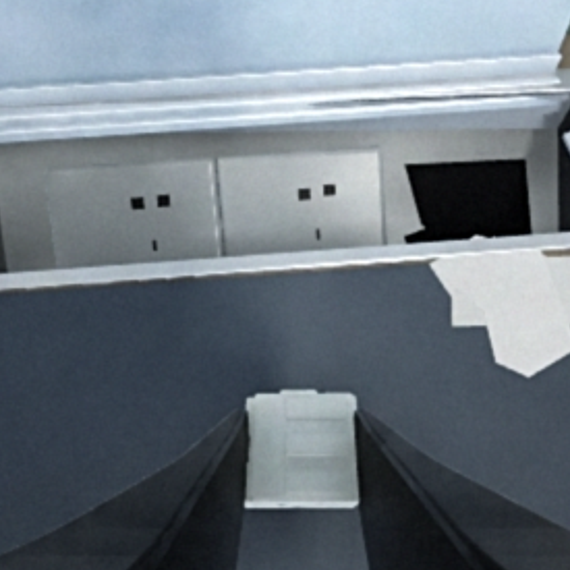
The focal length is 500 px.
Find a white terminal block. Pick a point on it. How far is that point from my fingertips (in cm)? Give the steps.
Where the fingertips would meet: at (296, 424), depth ≈ 11.3 cm
White terminal block: at (297, 428), depth ≈ 11.0 cm
Forward = object depth − fingertip depth = 11.0 − 11.3 = -0.3 cm
Right of the fingertips ≈ 0.0 cm
Down from the fingertips ≈ 0.0 cm
Distance = √(forward² + right² + down²) = √((-0.3)² + 0.0² + 0.0²) = 0.3 cm
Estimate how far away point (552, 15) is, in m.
0.233
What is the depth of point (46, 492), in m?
0.149
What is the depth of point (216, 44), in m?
0.230
